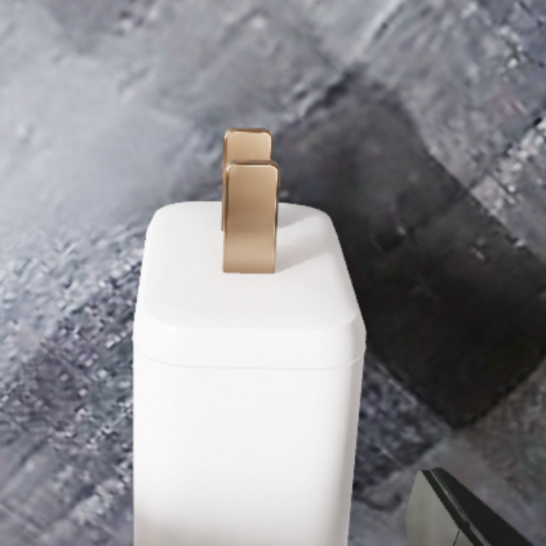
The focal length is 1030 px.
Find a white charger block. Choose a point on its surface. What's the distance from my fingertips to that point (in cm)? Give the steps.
Where the fingertips would meet: pixel (171, 458), depth ≈ 11.9 cm
White charger block: pixel (243, 523), depth ≈ 11.9 cm
Ahead = object depth - fingertip depth = 11.9 - 11.9 = 0.0 cm
Right of the fingertips ≈ 0.8 cm
Down from the fingertips ≈ 0.7 cm
Straight-line distance = √(ahead² + right² + down²) = √(0.0² + 0.8² + 0.7²) = 1.1 cm
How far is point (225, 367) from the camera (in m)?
0.11
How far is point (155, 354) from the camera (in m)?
0.11
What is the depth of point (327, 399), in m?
0.11
